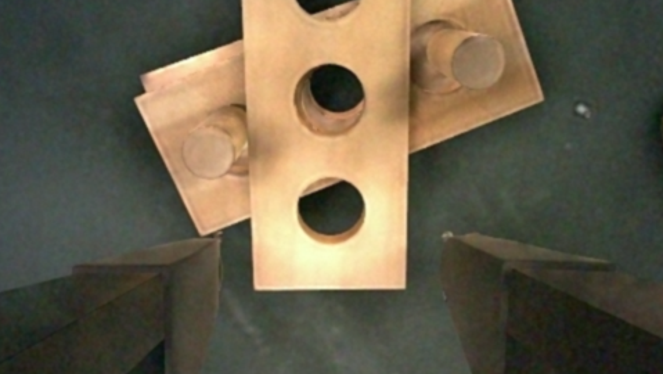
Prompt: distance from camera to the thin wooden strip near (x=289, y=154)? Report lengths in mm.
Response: Around 115 millimetres.

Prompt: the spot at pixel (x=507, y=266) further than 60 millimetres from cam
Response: Yes

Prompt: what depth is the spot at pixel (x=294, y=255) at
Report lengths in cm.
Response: Maybe 12.0 centimetres.

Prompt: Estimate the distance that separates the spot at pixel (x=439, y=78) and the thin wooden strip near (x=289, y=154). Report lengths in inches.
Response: It's about 1.3 inches.

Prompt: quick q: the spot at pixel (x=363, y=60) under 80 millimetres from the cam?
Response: No

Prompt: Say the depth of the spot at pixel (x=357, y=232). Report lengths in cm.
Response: Close to 11.9 centimetres.

